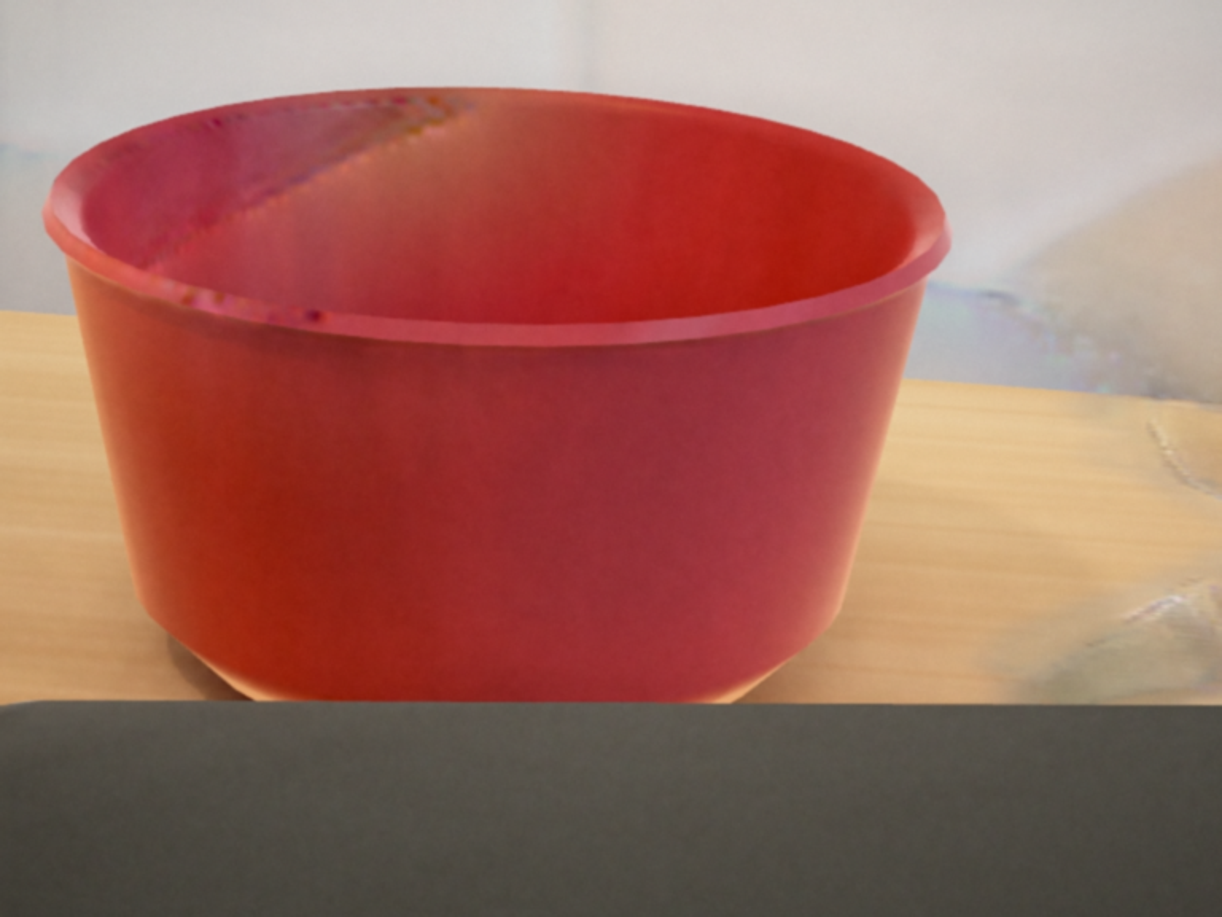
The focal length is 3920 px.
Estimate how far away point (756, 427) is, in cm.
41.7
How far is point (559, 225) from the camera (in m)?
0.50
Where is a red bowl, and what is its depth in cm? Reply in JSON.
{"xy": [506, 371], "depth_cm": 40.3}
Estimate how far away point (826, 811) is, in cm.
35.8
